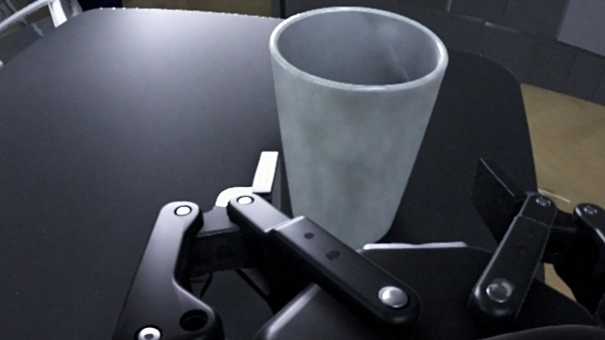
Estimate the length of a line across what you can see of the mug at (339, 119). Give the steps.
Physical size ≈ 7.3 cm
Opposite edges: (276, 98), (420, 146)
Size in the image = √((420 − 276)² + (146 − 98)²) = 152 px
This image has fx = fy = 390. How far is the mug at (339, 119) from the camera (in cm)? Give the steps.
Distance = focal length × physical size / size in the image = 390 × 7.3 / 152 = 18.7 cm
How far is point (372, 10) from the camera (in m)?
0.201
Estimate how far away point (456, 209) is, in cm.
26.3
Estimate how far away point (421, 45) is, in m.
0.191
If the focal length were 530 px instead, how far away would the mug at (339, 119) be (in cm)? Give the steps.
Distance = focal length × physical size / size in the image = 530 × 7.3 / 152 = 25.5 cm
